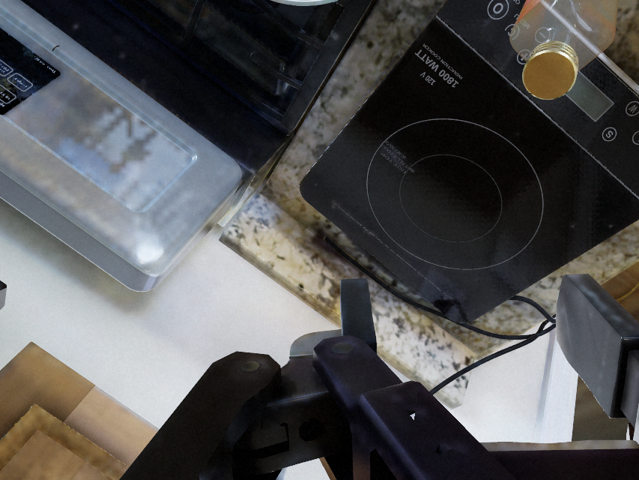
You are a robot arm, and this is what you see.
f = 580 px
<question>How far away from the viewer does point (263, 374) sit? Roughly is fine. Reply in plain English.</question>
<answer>Its depth is about 11 centimetres.</answer>
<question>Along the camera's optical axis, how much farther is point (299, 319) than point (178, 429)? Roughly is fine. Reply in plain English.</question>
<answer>Close to 70 centimetres.</answer>
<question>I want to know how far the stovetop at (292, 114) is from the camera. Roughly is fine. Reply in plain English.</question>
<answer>Roughly 72 centimetres.</answer>
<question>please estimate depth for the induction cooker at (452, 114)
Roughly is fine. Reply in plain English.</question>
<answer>Maybe 59 centimetres.</answer>
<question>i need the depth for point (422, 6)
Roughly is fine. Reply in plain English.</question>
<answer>The camera is 60 centimetres from point (422, 6).</answer>
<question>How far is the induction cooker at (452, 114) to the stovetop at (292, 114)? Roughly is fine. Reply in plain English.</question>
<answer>They're about 22 centimetres apart.</answer>
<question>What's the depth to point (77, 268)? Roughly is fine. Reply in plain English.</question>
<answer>Approximately 69 centimetres.</answer>
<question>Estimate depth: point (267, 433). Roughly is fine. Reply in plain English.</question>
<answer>The depth is 11 centimetres.</answer>
